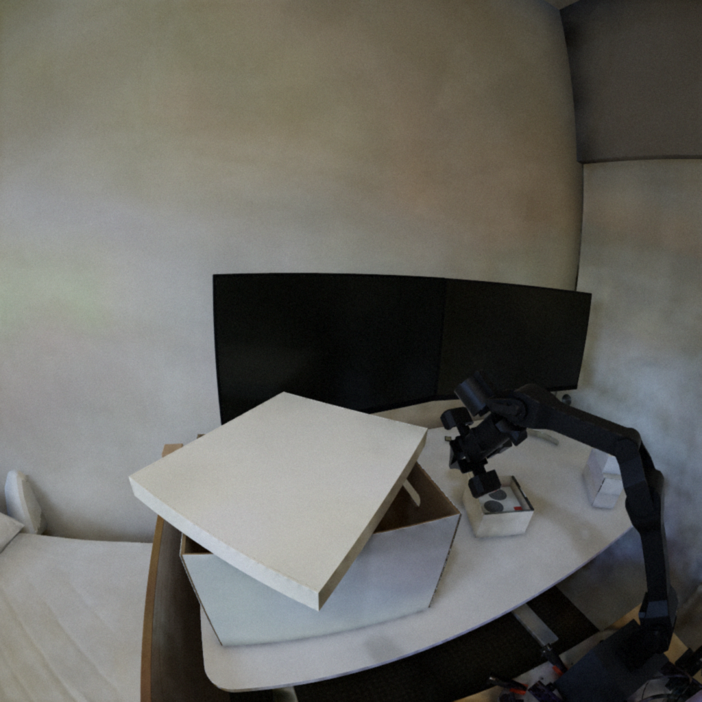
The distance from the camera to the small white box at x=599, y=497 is 29.1 inches.
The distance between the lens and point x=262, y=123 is 30.9 inches.
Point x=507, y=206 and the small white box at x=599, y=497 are 39.8 inches apart.
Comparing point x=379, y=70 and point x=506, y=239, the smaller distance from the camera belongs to point x=379, y=70.
